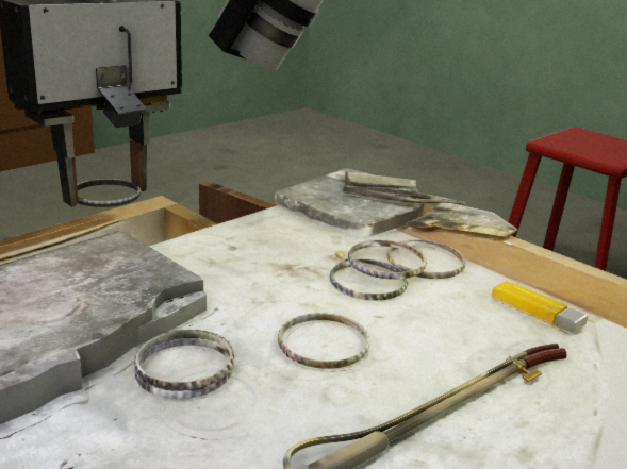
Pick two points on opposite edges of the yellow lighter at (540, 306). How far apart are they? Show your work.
Real size ≈ 7.5 cm
Edges: (493, 287), (584, 325)
Size in pixels = √((584 - 493)² + (325 - 287)²) = 99 px
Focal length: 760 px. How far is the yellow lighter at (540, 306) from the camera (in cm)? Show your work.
Distance = focal length × real size / size in pixels = 760 × 7.5 / 99 = 57.6 cm
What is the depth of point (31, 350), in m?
0.453
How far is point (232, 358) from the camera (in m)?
0.481
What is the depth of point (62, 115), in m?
0.637
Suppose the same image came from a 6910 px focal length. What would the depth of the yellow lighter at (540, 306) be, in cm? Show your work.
Distance = focal length × real size / size in pixels = 6910 × 7.5 / 99 = 523.5 cm
